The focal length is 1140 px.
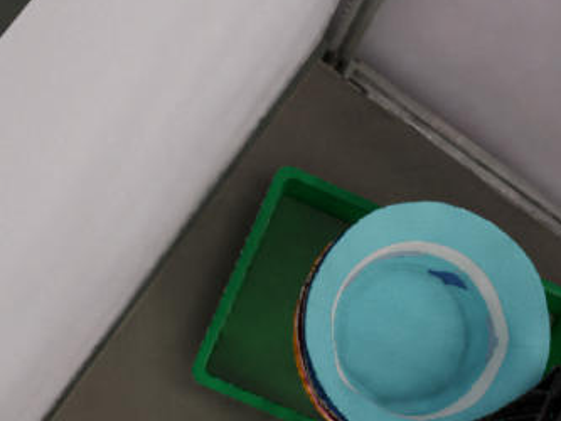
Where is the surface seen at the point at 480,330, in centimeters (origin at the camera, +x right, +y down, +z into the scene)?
(20.7, 12.4, 116.5)

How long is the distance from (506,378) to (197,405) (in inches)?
13.24

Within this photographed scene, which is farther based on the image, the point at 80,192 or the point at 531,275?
the point at 531,275

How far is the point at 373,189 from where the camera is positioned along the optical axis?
1291 millimetres

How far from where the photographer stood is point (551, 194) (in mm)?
1367

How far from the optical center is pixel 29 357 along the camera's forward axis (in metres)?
0.818

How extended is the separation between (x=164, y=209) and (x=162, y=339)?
10.53 inches

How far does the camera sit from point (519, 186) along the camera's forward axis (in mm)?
1349

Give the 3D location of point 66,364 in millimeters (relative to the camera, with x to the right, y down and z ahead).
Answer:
(-204, 147, 1091)

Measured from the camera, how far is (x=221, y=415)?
122.2 centimetres

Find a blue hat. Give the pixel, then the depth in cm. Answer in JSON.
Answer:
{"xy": [363, 330], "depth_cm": 117.5}

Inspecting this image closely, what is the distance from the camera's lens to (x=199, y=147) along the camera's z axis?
946mm

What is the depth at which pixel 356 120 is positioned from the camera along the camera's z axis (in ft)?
4.281

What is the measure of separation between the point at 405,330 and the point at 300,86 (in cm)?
31.4

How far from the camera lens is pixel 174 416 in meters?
1.216

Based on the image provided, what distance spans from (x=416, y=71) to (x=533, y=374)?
15.76 inches

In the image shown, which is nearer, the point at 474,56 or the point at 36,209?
the point at 36,209

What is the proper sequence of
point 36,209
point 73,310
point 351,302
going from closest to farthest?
point 36,209
point 73,310
point 351,302
